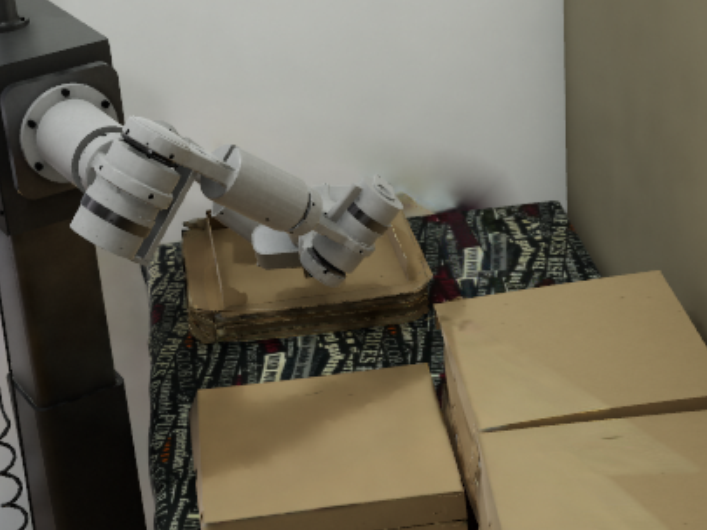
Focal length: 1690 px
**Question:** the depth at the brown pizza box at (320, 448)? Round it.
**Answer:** Maybe 7 feet.

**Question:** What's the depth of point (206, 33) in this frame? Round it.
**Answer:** 10 feet.

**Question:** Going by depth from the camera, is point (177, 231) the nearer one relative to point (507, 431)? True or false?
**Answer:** false

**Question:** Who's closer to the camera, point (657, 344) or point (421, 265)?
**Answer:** Point (657, 344) is in front.

